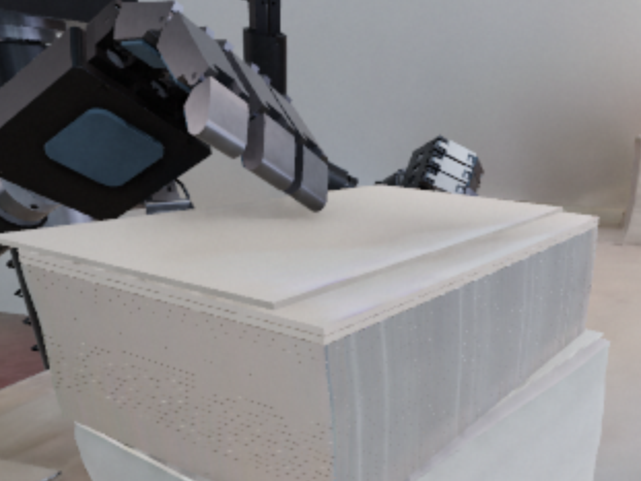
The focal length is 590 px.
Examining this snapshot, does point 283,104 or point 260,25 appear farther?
point 260,25

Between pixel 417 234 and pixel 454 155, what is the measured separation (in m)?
0.82

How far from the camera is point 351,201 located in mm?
461

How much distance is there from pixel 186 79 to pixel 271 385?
19.9 cm

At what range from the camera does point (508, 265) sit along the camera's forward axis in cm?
30.7

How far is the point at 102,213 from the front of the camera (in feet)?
1.80

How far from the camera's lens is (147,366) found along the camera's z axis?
272 mm

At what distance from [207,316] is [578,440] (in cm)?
30.8

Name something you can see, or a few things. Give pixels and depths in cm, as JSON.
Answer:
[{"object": "cardboard sheet", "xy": [262, 273], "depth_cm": 25.9}]

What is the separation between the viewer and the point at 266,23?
4.355 feet

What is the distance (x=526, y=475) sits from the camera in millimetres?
342

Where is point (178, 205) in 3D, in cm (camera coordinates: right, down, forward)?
(-10.6, -2.1, 54.8)

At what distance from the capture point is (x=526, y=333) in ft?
1.11

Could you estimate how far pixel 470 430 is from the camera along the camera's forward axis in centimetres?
29.5

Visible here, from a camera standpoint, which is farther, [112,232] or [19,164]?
[19,164]

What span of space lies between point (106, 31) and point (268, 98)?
0.354 feet

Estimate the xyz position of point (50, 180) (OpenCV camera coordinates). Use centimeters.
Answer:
(-18.3, -3.3, 51.3)
